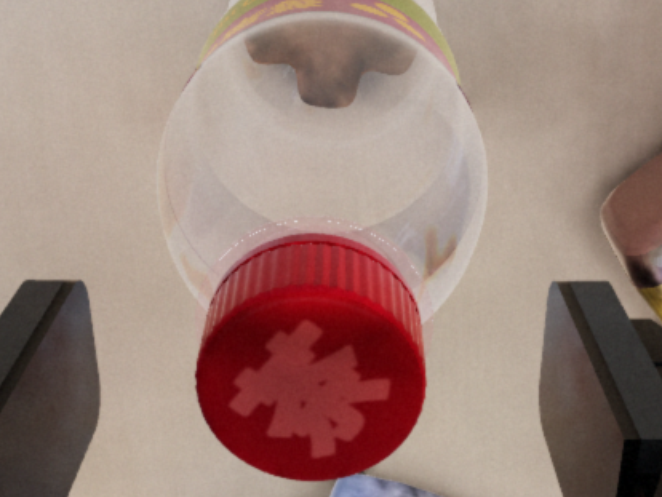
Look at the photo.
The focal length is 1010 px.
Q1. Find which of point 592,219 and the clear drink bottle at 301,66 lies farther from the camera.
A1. point 592,219

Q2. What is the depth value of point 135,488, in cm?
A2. 42.3

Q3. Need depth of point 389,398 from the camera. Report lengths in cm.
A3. 12.4

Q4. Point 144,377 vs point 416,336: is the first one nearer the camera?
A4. no

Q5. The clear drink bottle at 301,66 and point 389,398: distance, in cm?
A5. 6.3

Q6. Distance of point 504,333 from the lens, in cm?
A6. 38.9

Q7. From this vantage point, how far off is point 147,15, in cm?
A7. 34.0

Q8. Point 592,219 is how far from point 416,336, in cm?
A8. 25.9

